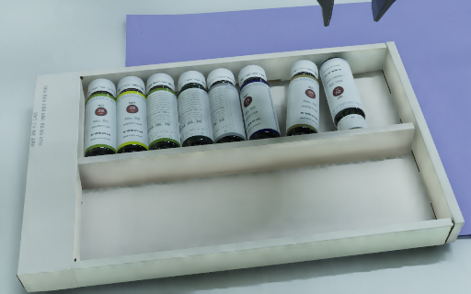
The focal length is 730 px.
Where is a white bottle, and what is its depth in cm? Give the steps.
Pixel: (331, 68)
Endpoints: (325, 95), (355, 86)
Size in the image = sqrt((355 - 325)^2 + (95 - 86)^2) = 31 px
True size ≈ 2.4 cm
Distance = focal length * true size / size in the image = 730 * 2.4 / 31 = 56.5 cm
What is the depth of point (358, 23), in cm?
64.7
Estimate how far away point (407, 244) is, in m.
0.48
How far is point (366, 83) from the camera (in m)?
0.59
